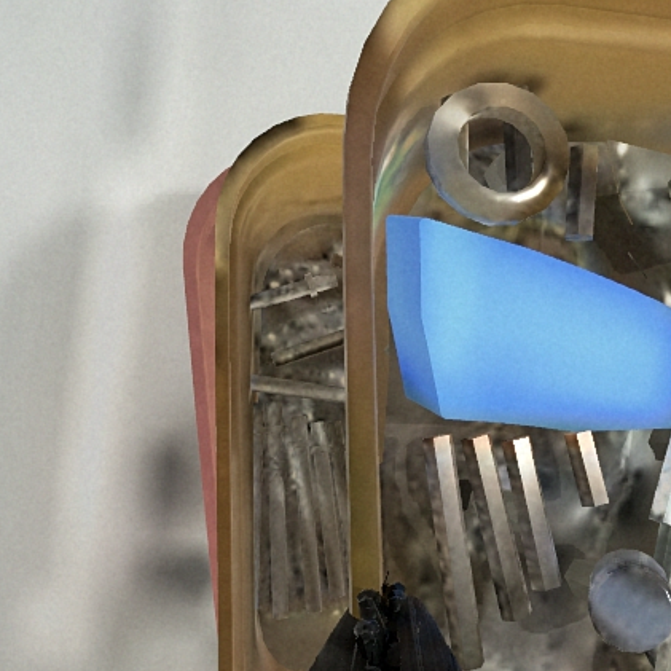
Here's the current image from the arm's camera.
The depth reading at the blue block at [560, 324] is 117 millimeters.
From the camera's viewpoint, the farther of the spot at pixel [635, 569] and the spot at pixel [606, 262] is the spot at pixel [606, 262].
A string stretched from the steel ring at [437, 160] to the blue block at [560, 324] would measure 32 millimeters.
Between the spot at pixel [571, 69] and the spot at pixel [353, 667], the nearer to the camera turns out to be the spot at pixel [353, 667].
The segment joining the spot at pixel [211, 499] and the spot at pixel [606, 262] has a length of 118 millimeters.
